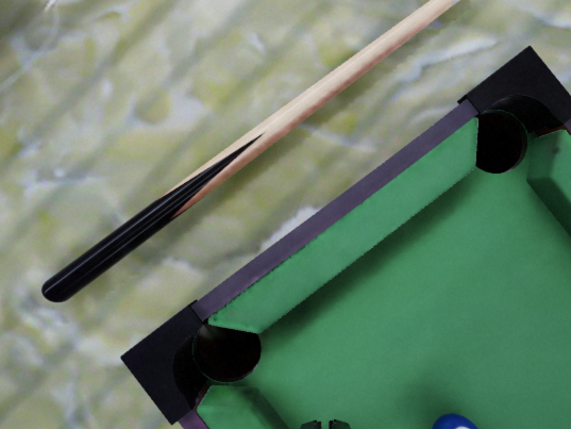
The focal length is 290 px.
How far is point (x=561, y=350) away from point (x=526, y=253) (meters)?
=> They're about 0.053 m apart.
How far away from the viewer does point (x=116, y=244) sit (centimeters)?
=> About 20.3 cm.
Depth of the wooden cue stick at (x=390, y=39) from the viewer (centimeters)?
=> I'd say 18.3 cm.
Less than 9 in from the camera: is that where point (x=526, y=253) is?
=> yes
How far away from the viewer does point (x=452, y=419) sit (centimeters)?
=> Roughly 13.2 cm.
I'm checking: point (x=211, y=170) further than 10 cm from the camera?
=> yes
